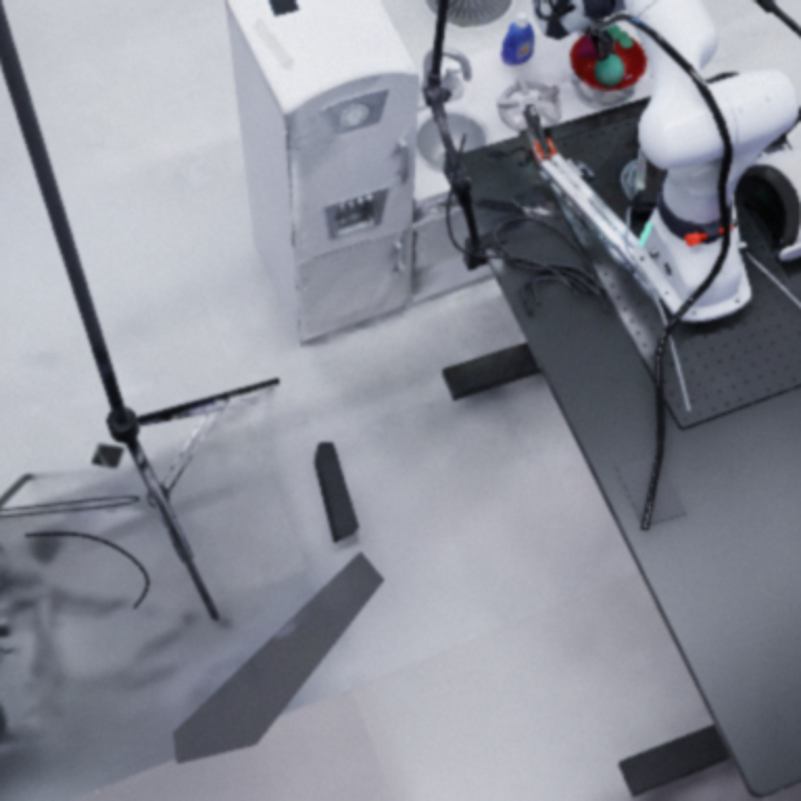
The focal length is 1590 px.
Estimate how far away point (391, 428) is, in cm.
339.2
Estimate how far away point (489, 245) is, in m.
2.733
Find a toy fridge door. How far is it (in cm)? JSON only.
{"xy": [328, 126], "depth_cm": 282.1}
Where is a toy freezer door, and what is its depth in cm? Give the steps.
Position in the image: (355, 270)
Endpoints: (298, 302), (410, 265)
Size in the image = √((410 - 298)² + (302 - 265)²) = 118 px
Real size ≈ 25.1 cm
Depth = focal length · real size / size in the image = 1590 · 25.1 / 118 = 338.2 cm
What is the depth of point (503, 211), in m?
2.774
